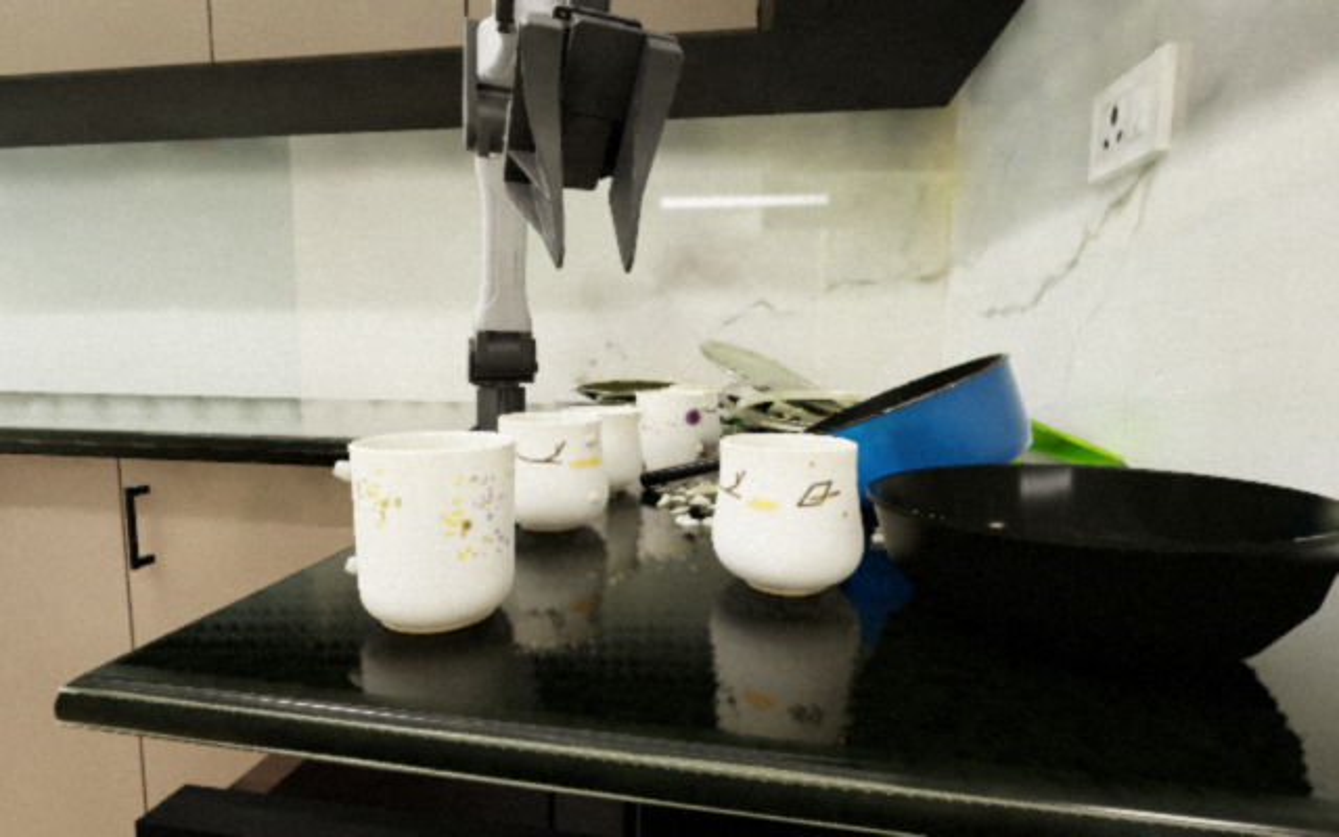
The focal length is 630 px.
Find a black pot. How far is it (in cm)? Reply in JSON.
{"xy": [1086, 553], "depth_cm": 19.9}
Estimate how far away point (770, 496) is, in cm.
27.4
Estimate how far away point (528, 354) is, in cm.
78.3
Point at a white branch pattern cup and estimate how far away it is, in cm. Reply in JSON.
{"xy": [789, 534], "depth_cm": 27.1}
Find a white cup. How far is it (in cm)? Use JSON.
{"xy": [457, 492], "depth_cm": 23.7}
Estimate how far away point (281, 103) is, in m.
1.230
